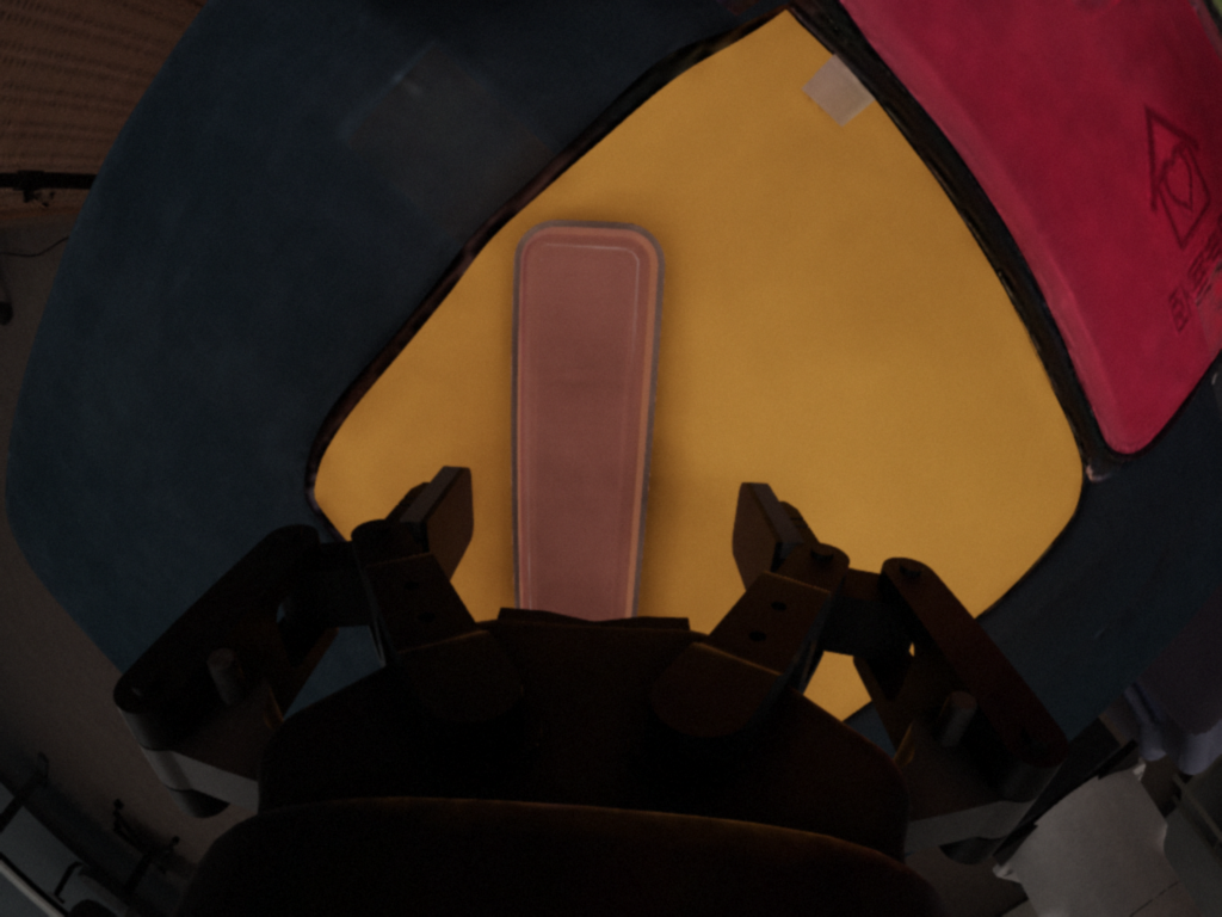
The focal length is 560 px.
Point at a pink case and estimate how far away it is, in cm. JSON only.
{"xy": [591, 362], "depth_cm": 17.5}
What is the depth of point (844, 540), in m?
0.225
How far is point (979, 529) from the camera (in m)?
0.224
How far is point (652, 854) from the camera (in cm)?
2.4
